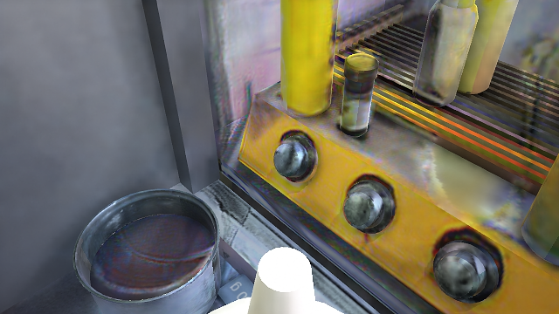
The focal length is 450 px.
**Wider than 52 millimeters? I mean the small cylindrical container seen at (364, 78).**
No

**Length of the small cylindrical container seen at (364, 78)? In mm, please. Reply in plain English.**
At its longest, the small cylindrical container seen at (364, 78) measures roughly 96 millimeters.

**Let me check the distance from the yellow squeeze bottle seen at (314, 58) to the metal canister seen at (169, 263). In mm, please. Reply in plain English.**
The distance from the yellow squeeze bottle seen at (314, 58) to the metal canister seen at (169, 263) is 308 millimeters.

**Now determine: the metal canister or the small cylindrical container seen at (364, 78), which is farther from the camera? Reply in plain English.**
Between the metal canister and the small cylindrical container seen at (364, 78), the more distant from the lens is the metal canister.

